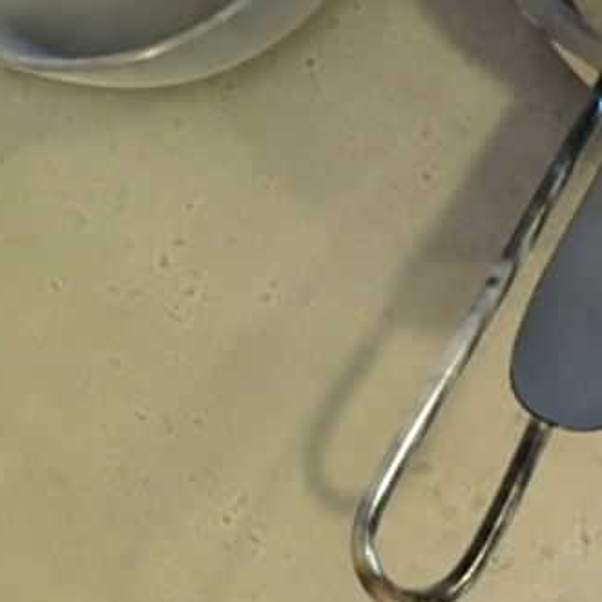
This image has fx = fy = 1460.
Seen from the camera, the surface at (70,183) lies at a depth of four hundred eighty-eight millimetres.
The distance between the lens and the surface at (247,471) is four hundred sixty-six millimetres.
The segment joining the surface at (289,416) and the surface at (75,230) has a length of ninety-seven millimetres.
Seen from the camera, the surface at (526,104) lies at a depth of four hundred fifty-one millimetres.
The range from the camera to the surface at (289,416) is four hundred sixty-three millimetres.
